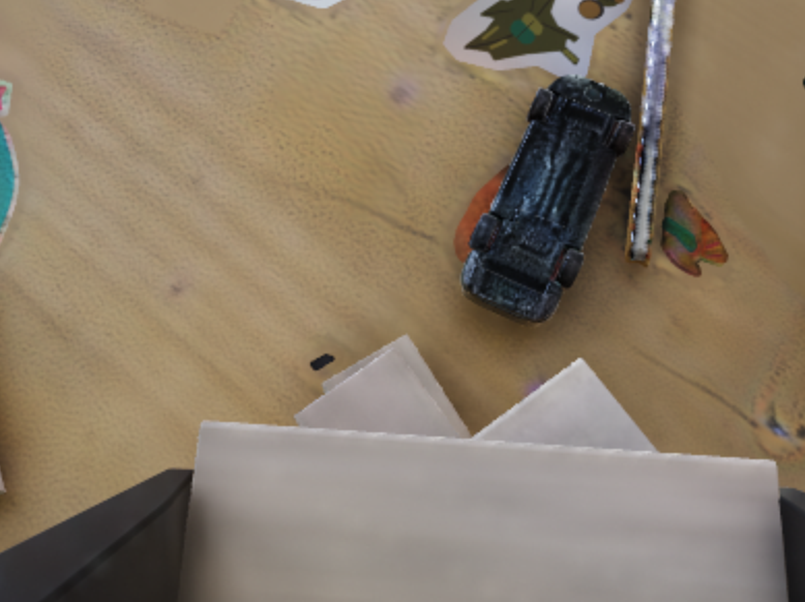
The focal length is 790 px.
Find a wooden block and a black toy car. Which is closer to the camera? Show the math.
Wooden block: pixel (255, 522), depth ≈ 10.1 cm
Black toy car: pixel (528, 212), depth ≈ 19.9 cm
Comparison: 10.1 < 19.9
Closer: wooden block
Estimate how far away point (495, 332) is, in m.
0.210
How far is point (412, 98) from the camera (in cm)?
23.2
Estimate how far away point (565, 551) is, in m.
0.099
